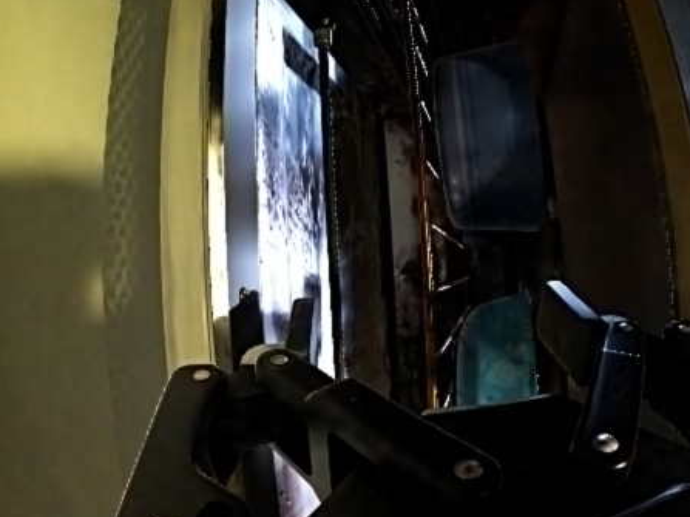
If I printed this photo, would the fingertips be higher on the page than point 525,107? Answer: No.
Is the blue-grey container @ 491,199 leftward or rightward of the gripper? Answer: It's right for the blue-grey container @ 491,199.
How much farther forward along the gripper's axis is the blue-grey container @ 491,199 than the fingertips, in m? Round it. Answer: 0.06 m more.
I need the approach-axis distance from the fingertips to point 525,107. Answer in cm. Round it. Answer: Still 5 cm.
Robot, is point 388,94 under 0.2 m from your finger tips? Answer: No.
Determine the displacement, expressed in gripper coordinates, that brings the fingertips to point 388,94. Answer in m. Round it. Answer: It's 0.02 m right, 0.08 m up and 0.26 m forward in the gripper's frame.
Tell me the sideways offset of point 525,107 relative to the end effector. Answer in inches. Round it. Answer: It comes to 2 in right.
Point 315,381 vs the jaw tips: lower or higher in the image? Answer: Point 315,381 is lower in the image.
